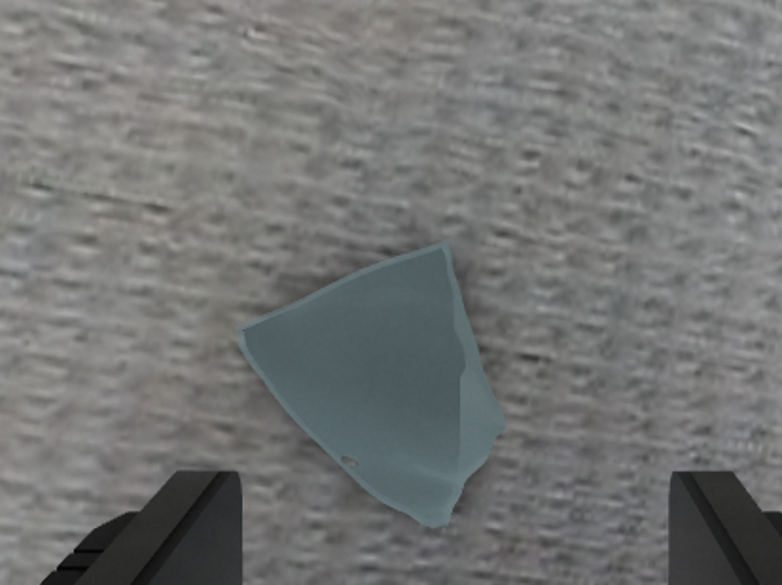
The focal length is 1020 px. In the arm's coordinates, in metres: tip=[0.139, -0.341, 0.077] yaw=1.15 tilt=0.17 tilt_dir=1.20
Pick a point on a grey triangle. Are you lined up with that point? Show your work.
Grey triangle: pixel (383, 356)
Spot straight below the gripper: (405, 415)
Offset right in the image ~ -0.004 m
Offset up in the image ~ 0.009 m
Image right, in the arm's axes = (cos(yaw), sin(yaw)) = (cos(1.15), sin(1.15)) = (0.408, 0.913)
Image up, in the arm's axes = (-sin(yaw), cos(yaw)) = (-0.913, 0.408)
Move = offset right * image right + offset up * image up = -0.004 * (0.408, 0.913) + 0.009 * (-0.913, 0.408) = (-0.010, 0.000) m
Goal = tip + move = (0.139, -0.341) + (-0.010, 0.000) = (0.129, -0.341) m
Distance to move = sqrt((-0.010)**2 + 0.000**2) = 0.010 m
Lined up (within 0.02 m)? 0.010 < 0.02, so yes
